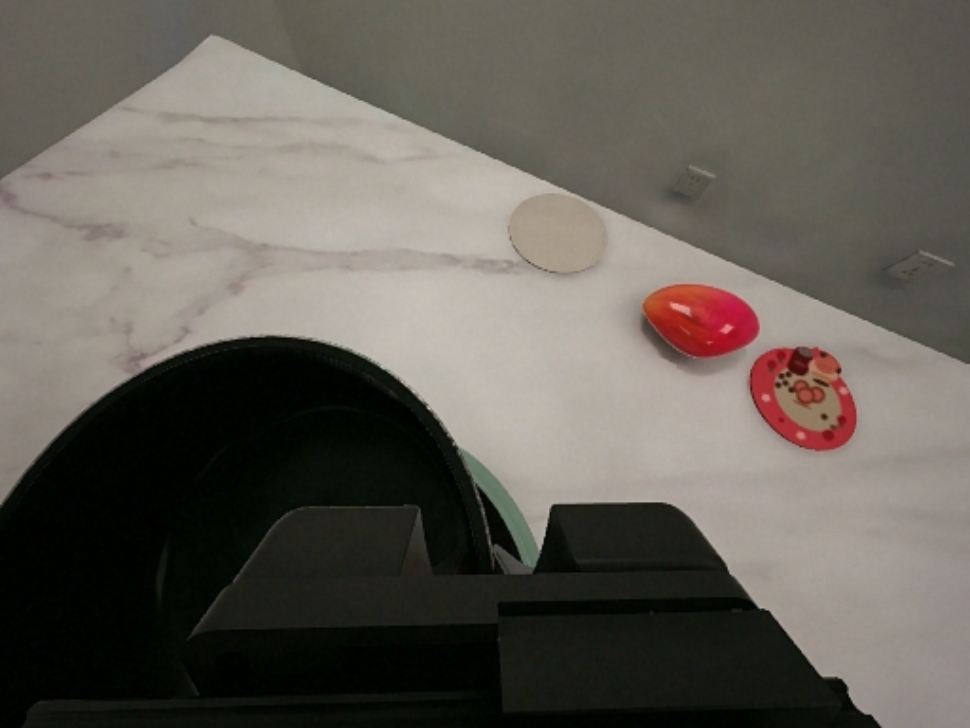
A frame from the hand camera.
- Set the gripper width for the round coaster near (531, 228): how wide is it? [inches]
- approximately 4.7 in
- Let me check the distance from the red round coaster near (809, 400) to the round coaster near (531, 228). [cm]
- approximately 35.5 cm
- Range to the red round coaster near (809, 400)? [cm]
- approximately 34.2 cm
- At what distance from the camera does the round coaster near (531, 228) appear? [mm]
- approximately 403 mm
